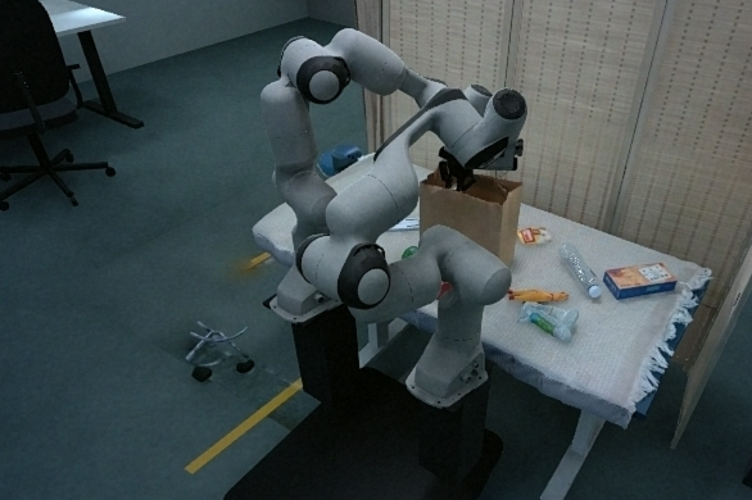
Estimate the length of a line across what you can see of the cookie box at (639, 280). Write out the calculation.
Actual size ≈ 21.3 cm
Edges: (606, 285), (673, 276)
Size in the image = √((673 − 606)² + (285 − 276)²) = 68 px
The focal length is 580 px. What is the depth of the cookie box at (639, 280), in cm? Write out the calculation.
Distance = focal length × actual size ÷ size in the image = 580 × 21.3 ÷ 68 = 181.7 cm
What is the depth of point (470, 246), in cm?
127.5
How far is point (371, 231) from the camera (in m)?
1.05
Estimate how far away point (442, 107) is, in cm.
117.5
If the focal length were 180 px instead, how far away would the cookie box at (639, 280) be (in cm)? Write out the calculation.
Distance = focal length × actual size ÷ size in the image = 180 × 21.3 ÷ 68 = 56.4 cm
